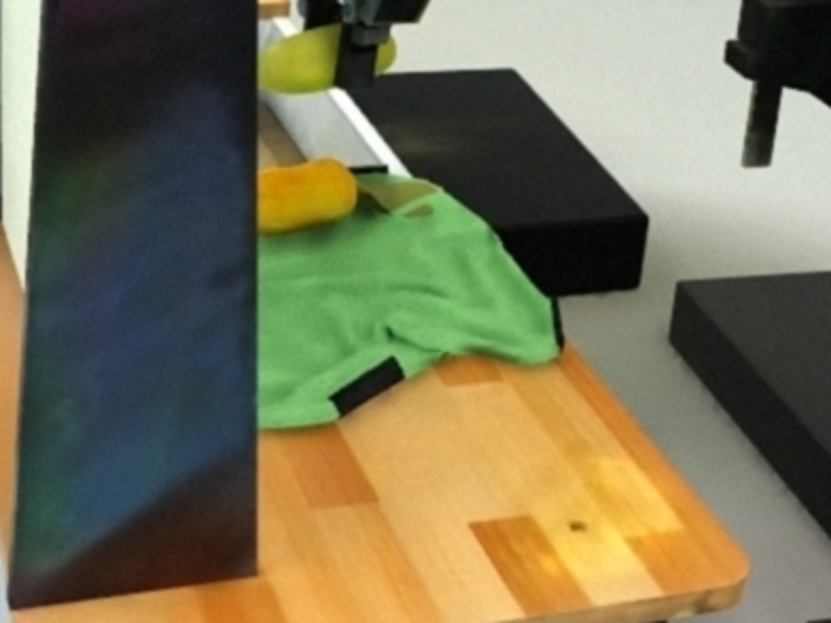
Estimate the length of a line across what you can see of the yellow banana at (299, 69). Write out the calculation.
Real span ≈ 3.3 cm
Edges: (299, 32), (299, 95)
Span in the image = 95 − 32 = 63 px
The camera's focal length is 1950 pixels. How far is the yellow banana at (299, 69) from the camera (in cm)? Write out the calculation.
Distance = focal length × real span / span in the image = 1950 × 3.3 / 63 = 102.1 cm
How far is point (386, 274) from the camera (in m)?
1.00
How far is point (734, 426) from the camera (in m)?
2.04
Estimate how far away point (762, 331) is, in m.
2.07
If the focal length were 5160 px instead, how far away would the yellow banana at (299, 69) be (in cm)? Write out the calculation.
Distance = focal length × real span / span in the image = 5160 × 3.3 / 63 = 270.3 cm
